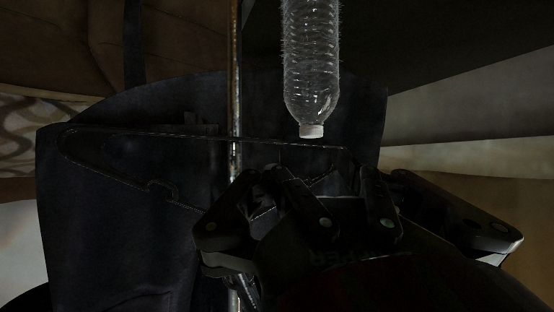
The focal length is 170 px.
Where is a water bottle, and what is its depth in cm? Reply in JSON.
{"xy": [301, 56], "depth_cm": 18.2}
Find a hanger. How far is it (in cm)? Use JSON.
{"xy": [78, 149], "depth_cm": 20.3}
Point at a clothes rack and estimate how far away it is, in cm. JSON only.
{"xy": [234, 80], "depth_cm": 28.9}
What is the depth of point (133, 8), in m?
0.34
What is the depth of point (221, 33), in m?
0.50
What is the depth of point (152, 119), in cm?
32.0
